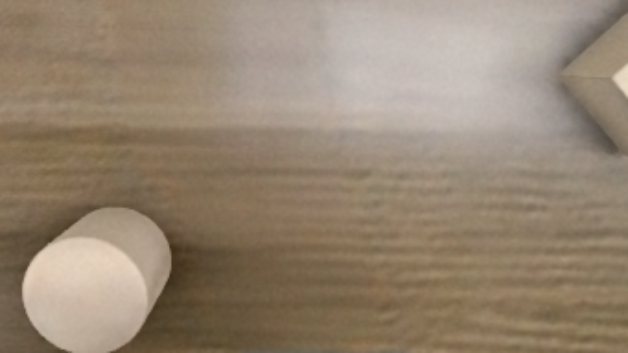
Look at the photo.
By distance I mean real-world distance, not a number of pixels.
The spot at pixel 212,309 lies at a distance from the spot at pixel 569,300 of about 9.9 cm.
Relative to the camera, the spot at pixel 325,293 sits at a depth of 18.4 cm.
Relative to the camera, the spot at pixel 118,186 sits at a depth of 17.7 cm.
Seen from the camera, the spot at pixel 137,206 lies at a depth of 17.8 cm.
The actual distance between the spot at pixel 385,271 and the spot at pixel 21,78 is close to 10.7 cm.
